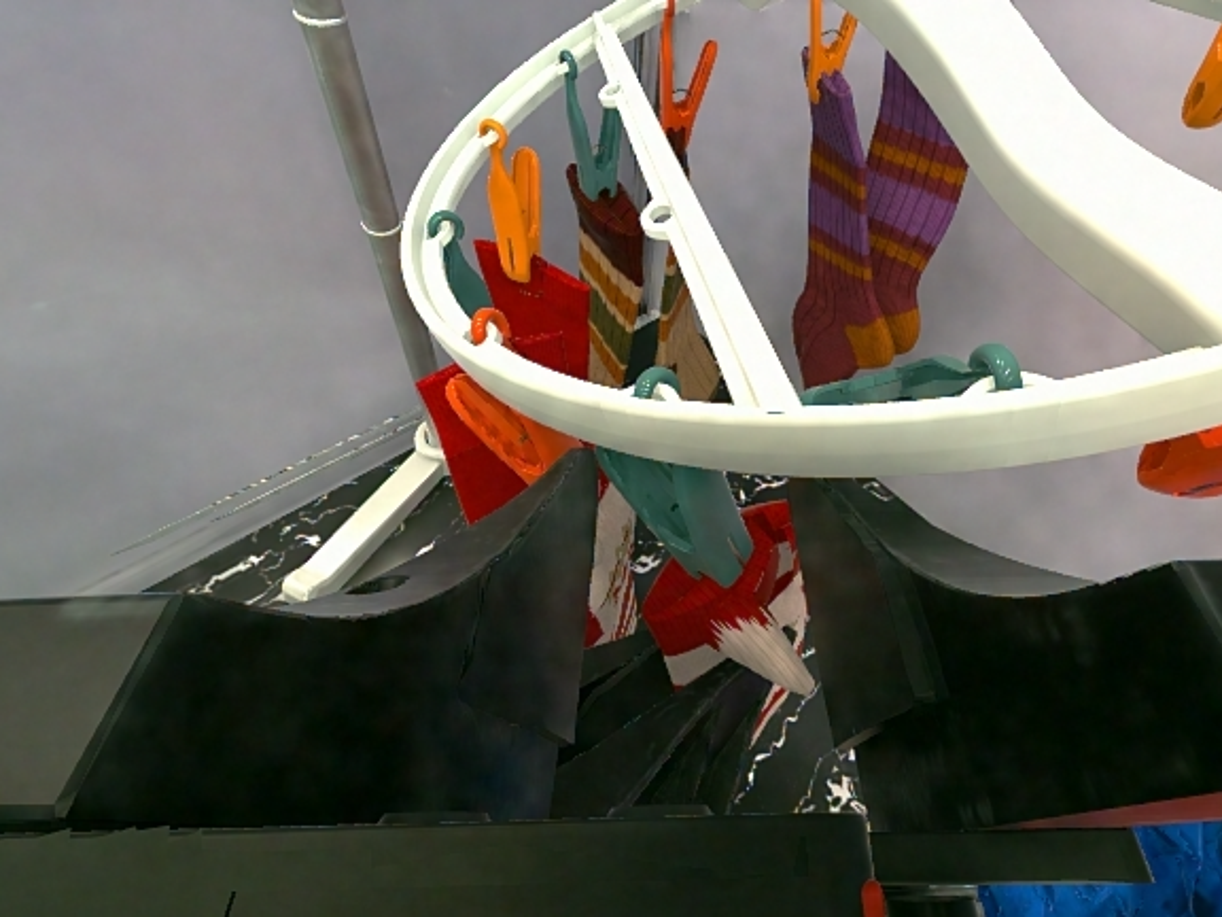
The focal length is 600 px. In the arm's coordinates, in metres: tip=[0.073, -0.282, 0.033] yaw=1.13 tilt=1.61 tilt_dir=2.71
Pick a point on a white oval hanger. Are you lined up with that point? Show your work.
White oval hanger: pixel (1108, 198)
Spot straight below the gripper: (680, 508)
Offset right in the picture ≈ 0.067 m
Offset up in the picture ≈ 0.014 m
Picture right, in the arm's axes = (cos(yaw), sin(yaw)) = (cos(1.13), sin(1.13)) = (0.427, 0.904)
Picture up, in the arm's axes = (-sin(yaw), cos(yaw)) = (-0.904, 0.427)
Move = offset right × picture right + offset up × picture up = 0.067 × (0.427, 0.904) + 0.014 × (-0.904, 0.427) = (0.016, 0.067) m
New position = tip + move = (0.073, -0.282) + (0.016, 0.067) = (0.089, -0.215) m
Length of the move = √(0.016² + 0.067²) = 0.069 m
Lined up (within 0.02 m)? 0.069 ≥ 0.02, so no
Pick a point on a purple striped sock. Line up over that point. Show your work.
Purple striped sock: pixel (819, 323)
Spot straight below the gripper: (680, 508)
Offset right in the picture ≈ 0.139 m
Offset up in the picture ≈ 0.287 m
Picture right, in the arm's axes = (cos(yaw), sin(yaw)) = (cos(1.13), sin(1.13)) = (0.427, 0.904)
Picture up, in the arm's axes = (-sin(yaw), cos(yaw)) = (-0.904, 0.427)
Move = offset right × picture right + offset up × picture up = 0.139 × (0.427, 0.904) + 0.287 × (-0.904, 0.427) = (-0.200, 0.248) m
New position = tip + move = (0.073, -0.282) + (-0.200, 0.248) = (-0.127, -0.034) m
Length of the move = √((-0.200)² + 0.248²) = 0.319 m
Lined up already (within 0.02 m)? 0.319 ≥ 0.02, so no
